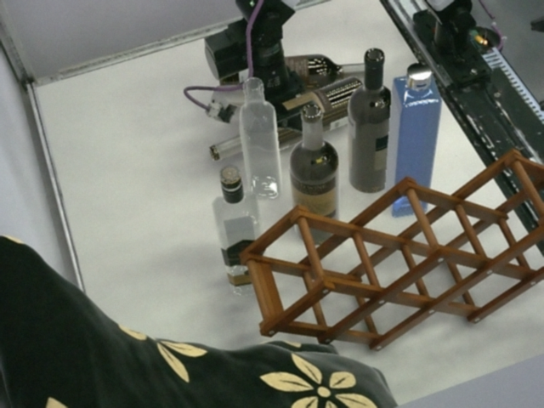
**Question:** how far away is the point at (x=210, y=120) from the camera in this shot
I need it in meters. Digits only.
**Answer:** 1.54

**Question:** From the camera's point of view, is the point at (x=356, y=2) or the clear slim bottle seen at (x=255, y=137) farther away?
**Answer:** point at (x=356, y=2)

**Question:** distance from the clear slim bottle seen at (x=255, y=137) to the brown wooden wine rack seen at (x=318, y=291), in meters? Digits only.
**Answer:** 0.32

